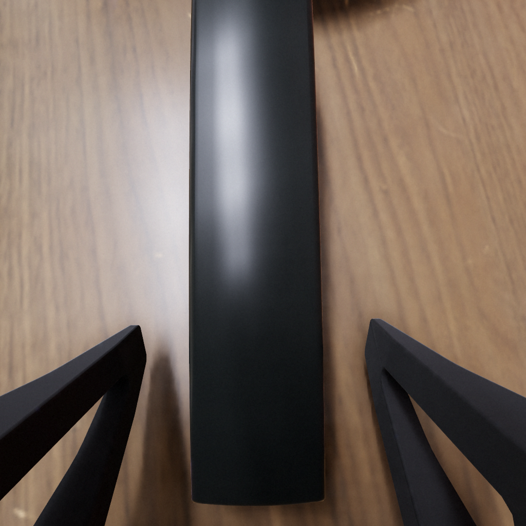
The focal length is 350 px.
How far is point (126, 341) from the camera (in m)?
0.096
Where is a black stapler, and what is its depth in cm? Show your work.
Pixel: (261, 444)
Endpoints: (185, 254), (320, 250)
Size in pixels = sqrt((320 - 185)^2 + (254 - 250)^2) = 135 px
Actual size: about 3.0 cm
Distance from the camera = focal length * actual size / size in pixels = 350 * 3.0 / 135 = 7.8 cm
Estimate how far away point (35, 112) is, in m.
0.140
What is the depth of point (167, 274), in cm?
12.8
